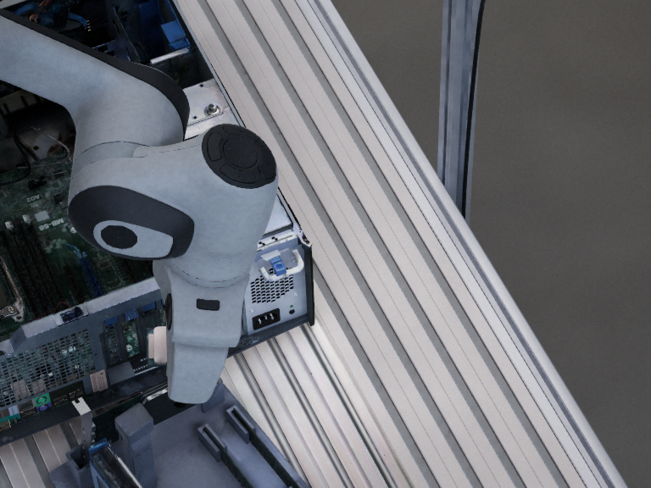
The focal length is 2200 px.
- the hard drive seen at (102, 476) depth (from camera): 2.12 m
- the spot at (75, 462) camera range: 2.26 m
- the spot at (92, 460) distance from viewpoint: 2.12 m
